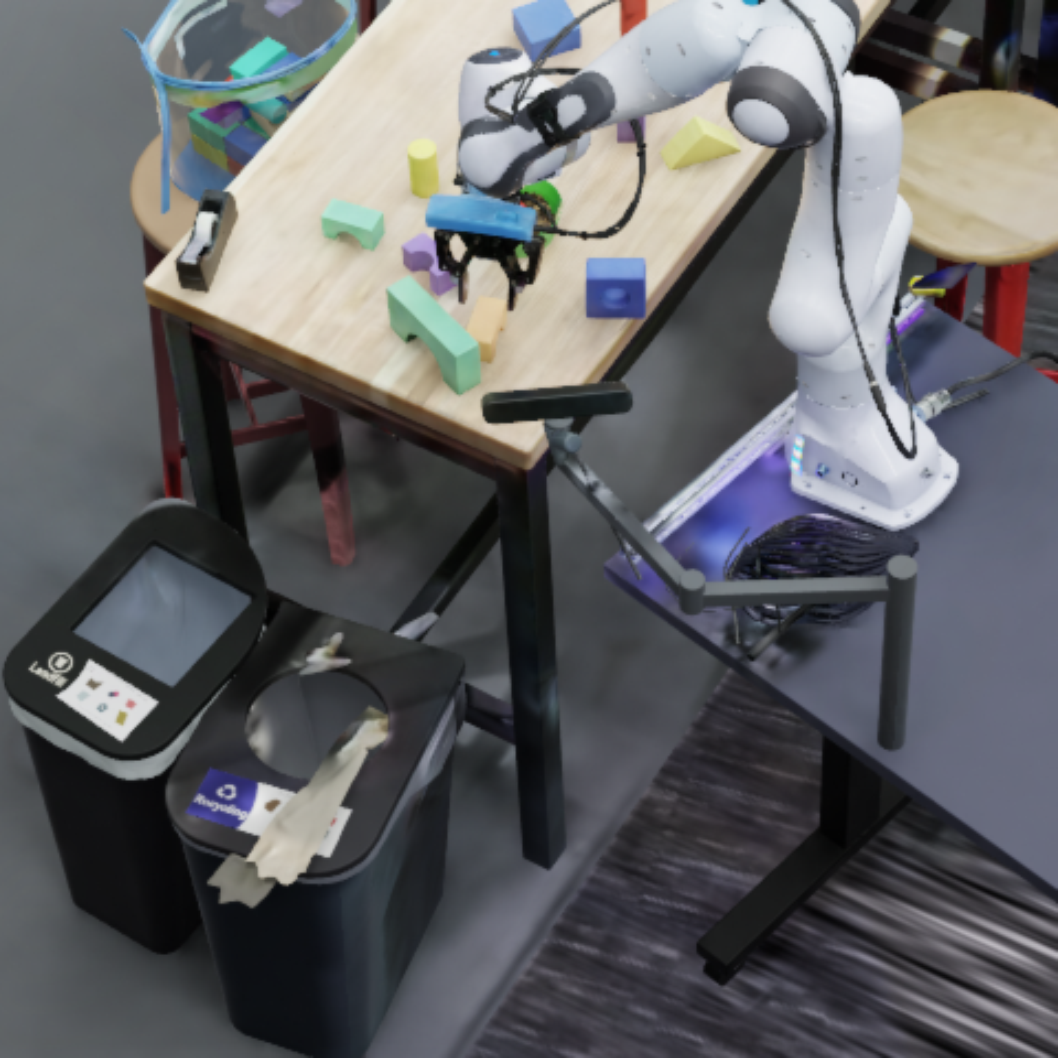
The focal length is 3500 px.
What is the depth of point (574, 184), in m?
4.69
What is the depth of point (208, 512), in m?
5.00
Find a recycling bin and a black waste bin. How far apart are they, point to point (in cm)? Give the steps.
Recycling bin: pixel (338, 891), depth: about 464.8 cm
Black waste bin: pixel (73, 697), depth: about 479.0 cm
Difference in the image plane: about 44.1 cm
Depth difference = 479.0 - 464.8 = 14.2 cm
Total distance = sqrt(difference in the image plane^2 + depth difference^2) = sqrt(44.1^2 + 14.2^2) = 46.3 cm
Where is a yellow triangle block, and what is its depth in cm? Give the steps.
Location: (713, 142)
Edges: (663, 149), (729, 131)
Span in pixels = sqrt((729 - 663)^2 + (149 - 131)^2) = 68 px
Actual span: about 9.1 cm
Distance from the camera = focal length * actual span / span in pixels = 3500 * 9.1 / 68 = 468.4 cm
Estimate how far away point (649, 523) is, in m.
4.42
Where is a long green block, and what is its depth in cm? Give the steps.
Location: (457, 369)
Edges: (387, 288), (480, 381)
Span in pixels = sqrt((480 - 387)^2 + (381 - 288)^2) = 132 px
Actual span: about 16.9 cm
Distance from the camera = focal length * actual span / span in pixels = 3500 * 16.9 / 132 = 448.1 cm
